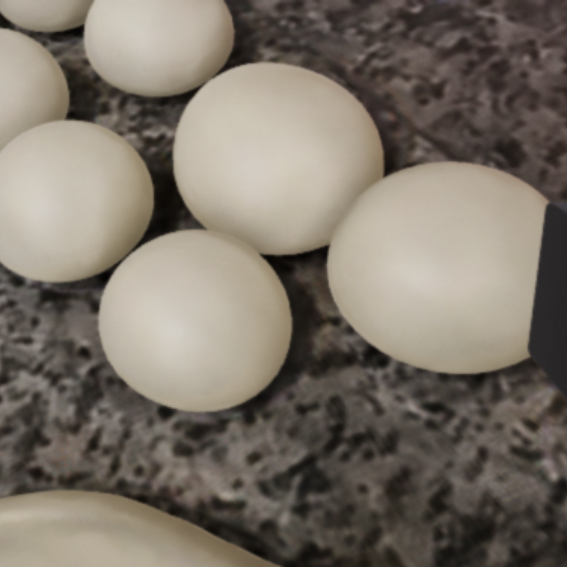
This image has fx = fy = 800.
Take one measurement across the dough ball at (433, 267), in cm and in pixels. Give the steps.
Real span ≈ 5.7 cm
Edge pixels: (421, 367), (446, 161)
Span in the image = sqrt((446 - 421)^2 + (367 - 161)^2) = 208 px
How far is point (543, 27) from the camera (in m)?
0.295
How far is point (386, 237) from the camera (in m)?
0.207
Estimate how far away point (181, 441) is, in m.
0.220
